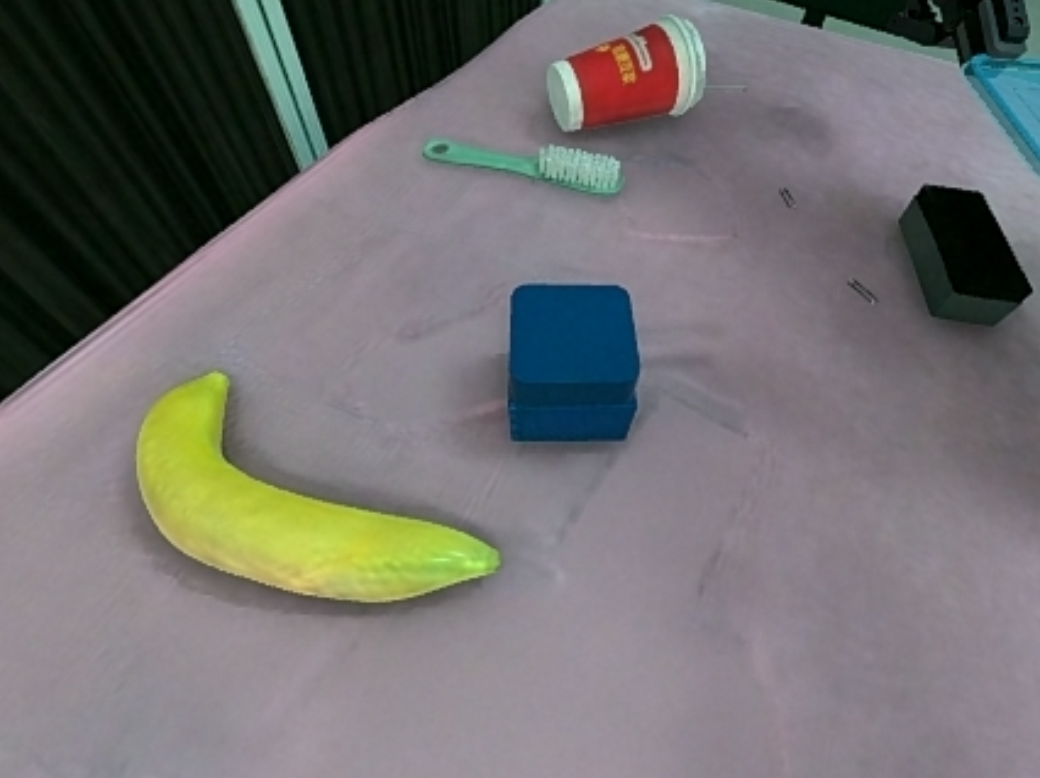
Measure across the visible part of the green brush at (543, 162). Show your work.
Real size: about 17.1 cm
Endpoints: (430, 139), (624, 180)
Size in pixels = sqrt((624 - 430)^2 + (180 - 139)^2) = 198 px
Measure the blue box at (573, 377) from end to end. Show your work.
Real size: about 8.4 cm
Endpoints: (573, 285), (573, 440)
Size in pixels = 440 - 285 = 155 px
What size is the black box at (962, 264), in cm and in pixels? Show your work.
Real size: about 12.1 cm
Endpoints: (922, 188), (994, 326)
Size in pixels = sqrt((994 - 922)^2 + (326 - 188)^2) = 156 px
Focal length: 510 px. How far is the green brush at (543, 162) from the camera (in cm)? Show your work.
Distance = focal length * real size / size in pixels = 510 * 17.1 / 198 = 44.0 cm
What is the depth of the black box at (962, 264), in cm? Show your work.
Distance = focal length * real size / size in pixels = 510 * 12.1 / 156 = 39.6 cm
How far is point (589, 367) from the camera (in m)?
0.245
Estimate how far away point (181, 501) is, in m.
0.214
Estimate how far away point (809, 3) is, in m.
1.197
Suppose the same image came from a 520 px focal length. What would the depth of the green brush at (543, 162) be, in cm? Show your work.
Distance = focal length * real size / size in pixels = 520 * 17.1 / 198 = 44.9 cm
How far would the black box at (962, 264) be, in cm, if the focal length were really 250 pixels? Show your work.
Distance = focal length * real size / size in pixels = 250 * 12.1 / 156 = 19.4 cm
